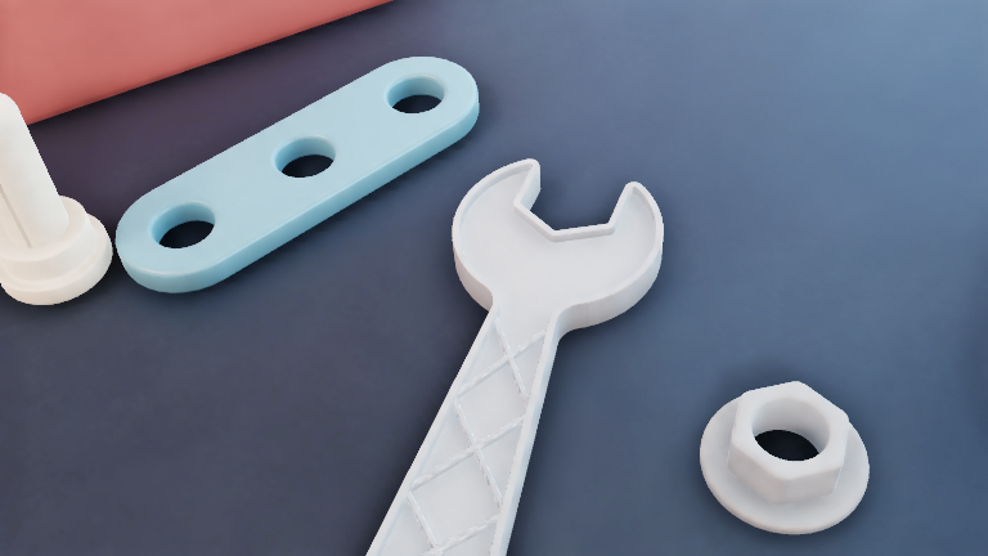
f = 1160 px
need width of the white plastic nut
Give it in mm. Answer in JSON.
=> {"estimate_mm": 29}
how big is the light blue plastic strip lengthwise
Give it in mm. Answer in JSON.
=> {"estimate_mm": 101}
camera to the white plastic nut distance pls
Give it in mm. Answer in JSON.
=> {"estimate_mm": 221}
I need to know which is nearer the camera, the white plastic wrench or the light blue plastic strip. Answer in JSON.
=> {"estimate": "white plastic wrench"}
